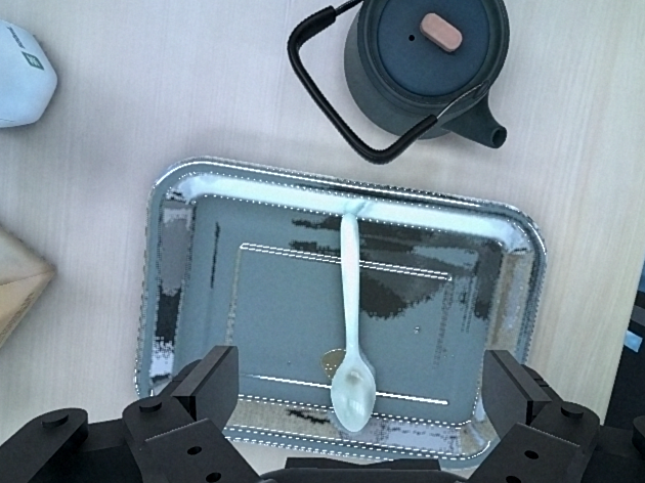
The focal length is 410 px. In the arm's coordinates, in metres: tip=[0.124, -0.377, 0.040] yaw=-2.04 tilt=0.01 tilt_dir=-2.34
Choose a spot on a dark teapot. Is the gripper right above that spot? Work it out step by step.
Dark teapot: pixel (431, 118)
Going straight down, the gripper lands at: (358, 282)
Error right in the picture ≈ 0.035 m
Error up in the picture ≈ 0.099 m
Picture right, in the arm's axes = (cos(yaw), sin(yaw)) = (cos(-2.04), sin(-2.04)) = (-0.452, -0.892)
Picture up, in the arm's axes = (-sin(yaw), cos(yaw)) = (0.892, -0.452)
Move = error right × picture right + error up × picture up = 0.035 × (-0.452, -0.892) + 0.099 × (0.892, -0.452) = (0.072, -0.076) m
Target = tip + move = (0.124, -0.377) + (0.072, -0.076) = (0.196, -0.453) m
Length of the move = √(0.072² + (-0.076)²) = 0.105 m
Lined up (within 0.02 m)? 0.105 ≥ 0.02, so no
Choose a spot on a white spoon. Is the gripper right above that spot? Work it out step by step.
White spoon: pixel (348, 398)
Going straight down, the gripper lands at: (358, 282)
Error right in the picture ≈ -0.004 m
Error up in the picture ≈ -0.084 m
Picture right, in the arm's axes = (cos(yaw), sin(yaw)) = (cos(-2.04), sin(-2.04)) = (-0.452, -0.892)
Picture up, in the arm's axes = (-sin(yaw), cos(yaw)) = (0.892, -0.452)
Move = error right × picture right + error up × picture up = -0.004 × (-0.452, -0.892) + (-0.084) × (0.892, -0.452) = (-0.073, 0.042) m
Target = tip + move = (0.124, -0.377) + (-0.073, 0.042) = (0.051, -0.335) m
Length of the move = √((-0.073)² + 0.042²) = 0.084 m
Lined up (within 0.02 m)? 0.084 ≥ 0.02, so no
